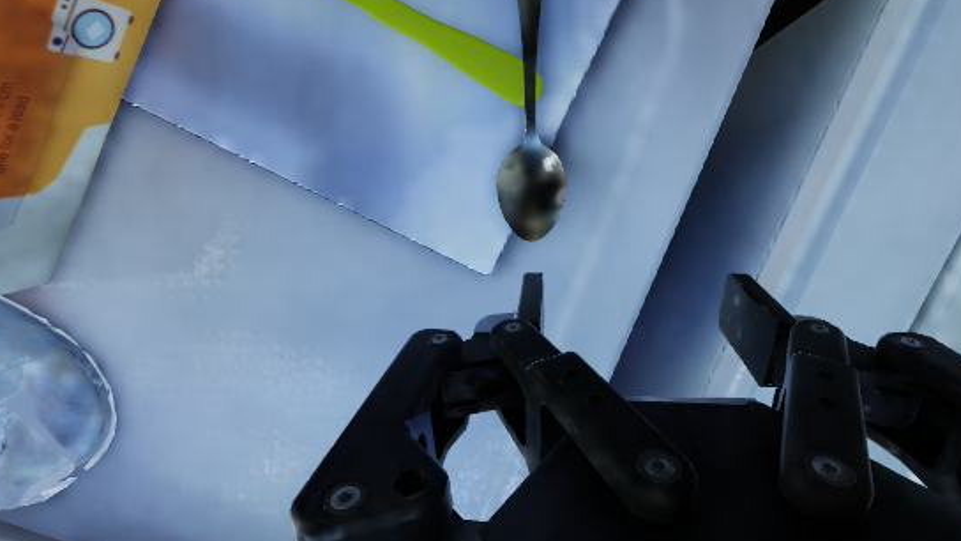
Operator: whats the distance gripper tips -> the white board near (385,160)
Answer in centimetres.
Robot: ~15.6 cm
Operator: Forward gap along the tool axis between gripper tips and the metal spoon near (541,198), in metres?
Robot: ~0.086 m
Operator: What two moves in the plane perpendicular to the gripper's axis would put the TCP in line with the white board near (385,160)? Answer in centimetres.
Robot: left by 11.8 cm; up by 3.0 cm
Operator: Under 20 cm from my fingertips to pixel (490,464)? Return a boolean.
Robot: true
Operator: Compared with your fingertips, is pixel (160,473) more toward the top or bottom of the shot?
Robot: bottom
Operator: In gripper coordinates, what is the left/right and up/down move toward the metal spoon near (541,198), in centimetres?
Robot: left by 3.4 cm; up by 1.2 cm
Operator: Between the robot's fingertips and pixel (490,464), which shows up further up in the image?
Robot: the robot's fingertips
